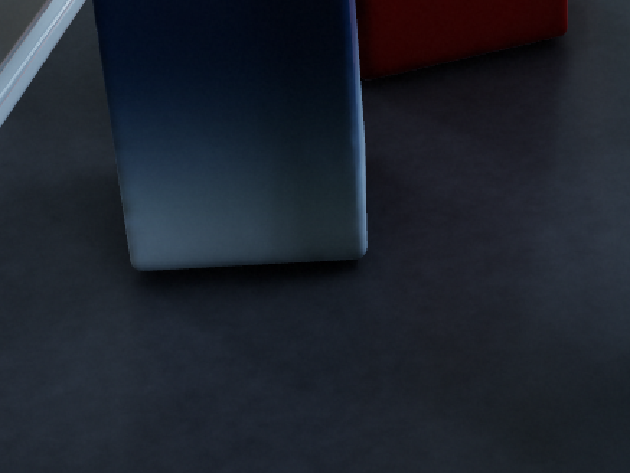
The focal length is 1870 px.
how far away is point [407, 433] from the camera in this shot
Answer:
roughly 176 mm
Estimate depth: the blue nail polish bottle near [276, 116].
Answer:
roughly 192 mm
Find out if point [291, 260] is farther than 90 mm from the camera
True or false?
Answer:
true
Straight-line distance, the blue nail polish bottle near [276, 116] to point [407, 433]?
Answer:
roughly 37 mm
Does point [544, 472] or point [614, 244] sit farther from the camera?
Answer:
point [614, 244]
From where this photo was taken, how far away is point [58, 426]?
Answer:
roughly 181 mm
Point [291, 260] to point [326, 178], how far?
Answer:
roughly 11 mm
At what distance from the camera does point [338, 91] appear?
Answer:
roughly 190 mm
